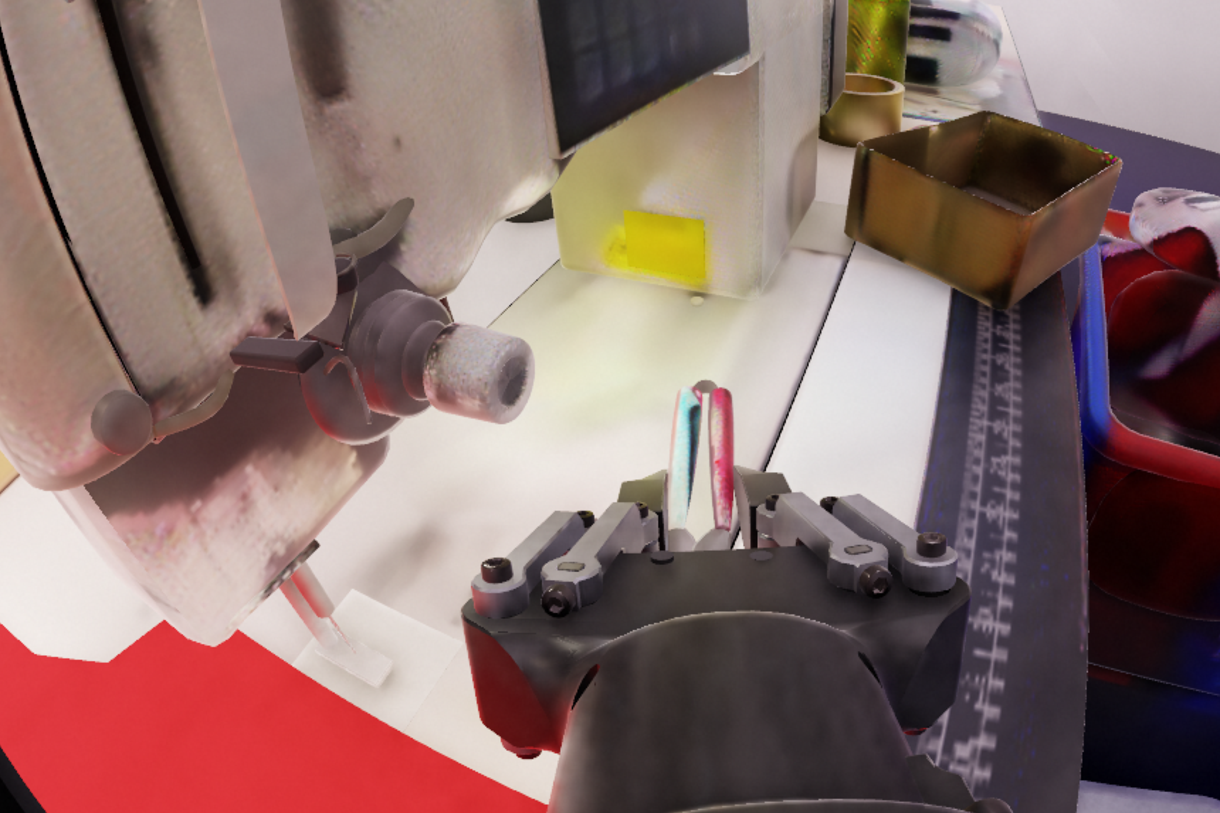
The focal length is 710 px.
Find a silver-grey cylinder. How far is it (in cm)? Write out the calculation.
Pixel: (501, 380)
Endpoints: (468, 418), (490, 329)
Apparent size = √((490 - 468)² + (418 - 329)²) = 92 px
Real size ≈ 1.6 cm
Distance = focal length · real size / apparent size = 710 · 1.6 / 92 = 12.3 cm
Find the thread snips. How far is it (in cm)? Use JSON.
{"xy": [692, 403], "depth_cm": 25.2}
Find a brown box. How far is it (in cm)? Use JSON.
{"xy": [1044, 185], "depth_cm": 42.7}
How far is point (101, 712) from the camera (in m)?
0.172
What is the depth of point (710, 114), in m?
0.310
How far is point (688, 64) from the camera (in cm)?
21.0
